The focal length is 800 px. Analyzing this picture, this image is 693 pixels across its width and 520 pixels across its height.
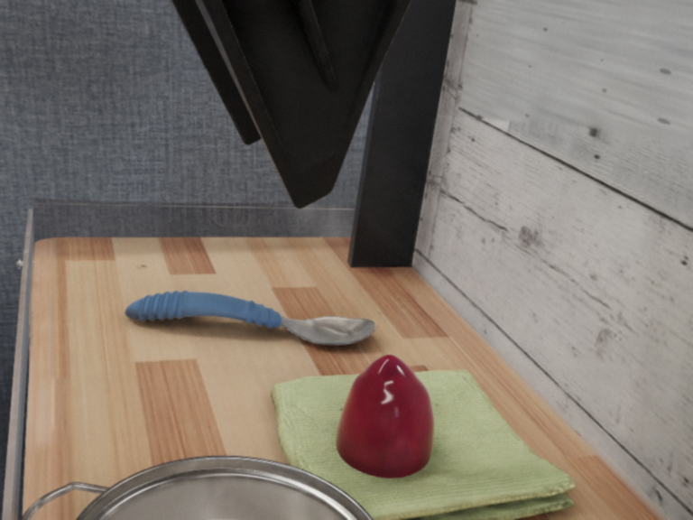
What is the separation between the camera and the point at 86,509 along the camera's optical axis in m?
0.253

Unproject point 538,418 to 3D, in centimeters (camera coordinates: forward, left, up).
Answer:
(40.1, -9.6, -7.9)

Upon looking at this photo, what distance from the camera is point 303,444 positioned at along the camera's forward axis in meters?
0.340

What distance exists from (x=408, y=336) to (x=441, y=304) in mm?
57

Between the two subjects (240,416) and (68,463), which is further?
(240,416)

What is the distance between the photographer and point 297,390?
379 millimetres

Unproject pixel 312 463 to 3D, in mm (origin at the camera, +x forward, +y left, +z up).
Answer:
(328, 14, -83)

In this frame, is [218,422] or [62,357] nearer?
[218,422]

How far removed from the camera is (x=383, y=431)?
32.2cm

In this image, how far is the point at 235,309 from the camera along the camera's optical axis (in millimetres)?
438

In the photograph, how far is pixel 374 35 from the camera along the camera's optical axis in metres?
0.223

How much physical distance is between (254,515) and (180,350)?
145 mm

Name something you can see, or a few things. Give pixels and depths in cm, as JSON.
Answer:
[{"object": "dark red rounded cone", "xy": [392, 445], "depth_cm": 32.2}, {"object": "spoon", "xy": [244, 309], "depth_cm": 44.0}]

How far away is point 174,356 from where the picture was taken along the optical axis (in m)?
0.414

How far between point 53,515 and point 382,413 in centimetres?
12.9

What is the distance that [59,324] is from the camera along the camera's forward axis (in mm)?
430

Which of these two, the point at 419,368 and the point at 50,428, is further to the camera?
the point at 419,368

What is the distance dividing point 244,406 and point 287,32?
0.211m
